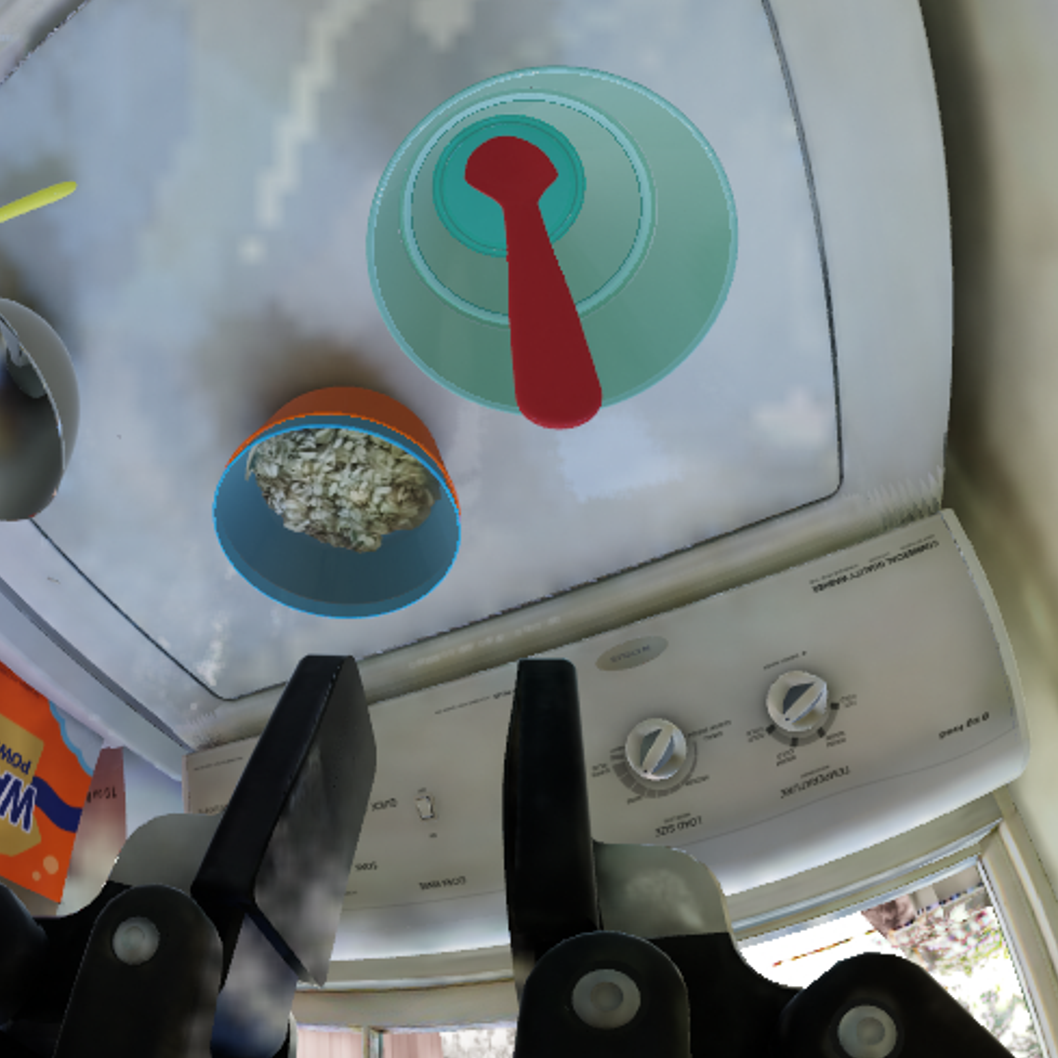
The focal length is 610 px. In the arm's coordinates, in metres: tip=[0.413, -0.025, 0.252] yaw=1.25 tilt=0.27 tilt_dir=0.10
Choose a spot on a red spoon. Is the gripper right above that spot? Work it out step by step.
Red spoon: pixel (546, 364)
Spot straight below the gripper: (454, 260)
Gap right in the image ≈ 0.025 m
Gap up in the image ≈ 0.006 m, ignoring height (the point only appears below the landing spot because of the viewpoint)
Image right, in the arm's axes = (cos(yaw), sin(yaw)) = (cos(1.25), sin(1.25)) = (0.315, 0.949)
Image up, in the arm's axes = (-sin(yaw), cos(yaw)) = (-0.949, 0.315)
Move = gap right × image right + gap up × image up = 0.025 × (0.315, 0.949) + 0.006 × (-0.949, 0.315) = (0.002, 0.026) m
Target = tip + move = (0.413, -0.025) + (0.002, 0.026) = (0.415, 0.001) m
Length of the move = √(0.002² + 0.026²) = 0.026 m
Lined up (within 0.02 m)? 0.026 ≥ 0.02, so no
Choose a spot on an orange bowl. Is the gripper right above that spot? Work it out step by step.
Orange bowl: pixel (340, 405)
Spot straight below the gripper: (454, 260)
Gap right in the image ≈ -0.053 m
Gap up in the image ≈ -0.048 m
Image right, in the arm's axes = (cos(yaw), sin(yaw)) = (cos(1.25), sin(1.25)) = (0.315, 0.949)
Image up, in the arm's axes = (-sin(yaw), cos(yaw)) = (-0.949, 0.315)
Move = gap right × image right + gap up × image up = -0.053 × (0.315, 0.949) + (-0.048) × (-0.949, 0.315) = (0.029, -0.065) m
Target = tip + move = (0.413, -0.025) + (0.029, -0.065) = (0.442, -0.090) m
Length of the move = √(0.029² + (-0.065)²) = 0.071 m
Lined up (within 0.02 m)? 0.071 ≥ 0.02, so no
